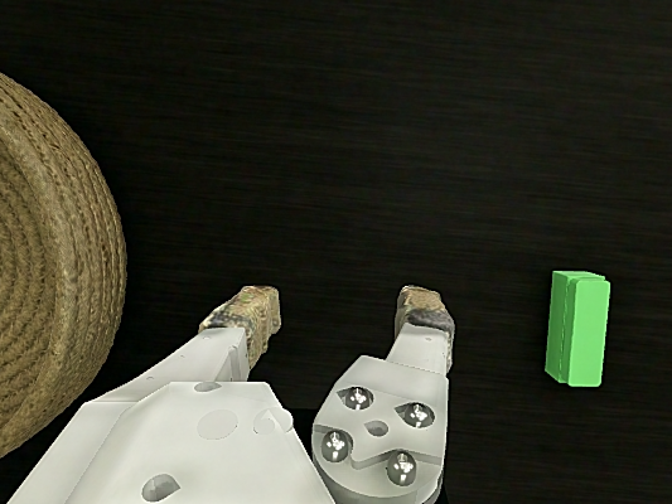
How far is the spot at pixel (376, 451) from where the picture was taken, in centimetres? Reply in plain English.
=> Looks like 5.9 cm.
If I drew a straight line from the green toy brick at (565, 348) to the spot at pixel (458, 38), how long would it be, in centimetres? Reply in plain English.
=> Around 16.6 cm.
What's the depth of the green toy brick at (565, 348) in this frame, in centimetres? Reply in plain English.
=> Approximately 21.5 cm.
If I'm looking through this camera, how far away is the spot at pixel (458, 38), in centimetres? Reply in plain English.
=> Looks like 21.1 cm.
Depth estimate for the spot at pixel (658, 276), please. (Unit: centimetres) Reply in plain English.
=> Roughly 22.6 cm.
